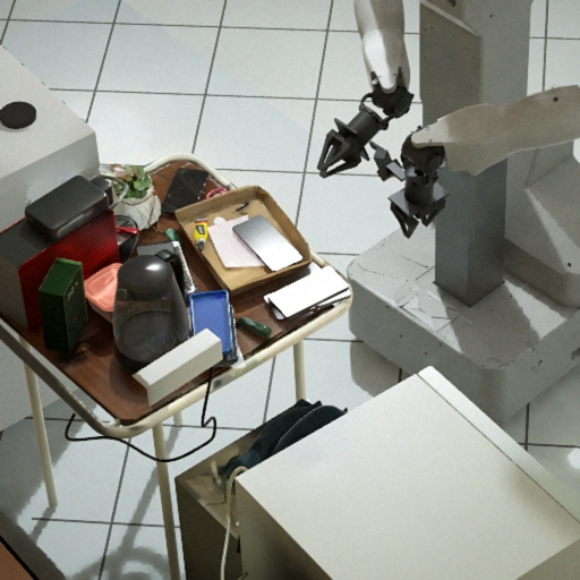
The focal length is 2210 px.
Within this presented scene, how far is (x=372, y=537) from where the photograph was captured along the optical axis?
12.491ft

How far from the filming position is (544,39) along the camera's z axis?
6.244 meters

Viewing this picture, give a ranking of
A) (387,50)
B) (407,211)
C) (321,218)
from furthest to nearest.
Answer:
(321,218) → (387,50) → (407,211)

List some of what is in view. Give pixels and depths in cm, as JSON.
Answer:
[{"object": "cardboard box tray", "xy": [263, 199], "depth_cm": 468.7}]

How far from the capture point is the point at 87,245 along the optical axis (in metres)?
4.434

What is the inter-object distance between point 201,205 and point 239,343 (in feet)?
1.279

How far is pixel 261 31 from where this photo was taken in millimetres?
6322

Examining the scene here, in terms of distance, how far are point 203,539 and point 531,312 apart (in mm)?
1132

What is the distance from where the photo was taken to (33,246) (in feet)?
14.310

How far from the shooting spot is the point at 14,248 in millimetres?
4359

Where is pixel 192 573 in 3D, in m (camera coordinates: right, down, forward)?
(-0.201, 0.582, 4.538)

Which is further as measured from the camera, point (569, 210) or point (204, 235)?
point (569, 210)

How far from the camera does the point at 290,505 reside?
386.5 centimetres

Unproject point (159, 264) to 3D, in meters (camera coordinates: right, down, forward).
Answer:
(-0.251, -0.049, 4.240)

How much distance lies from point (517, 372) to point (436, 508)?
4.122 feet

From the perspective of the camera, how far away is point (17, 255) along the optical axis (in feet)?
14.254

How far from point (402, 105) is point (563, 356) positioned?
92.3 centimetres

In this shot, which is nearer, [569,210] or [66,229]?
[66,229]
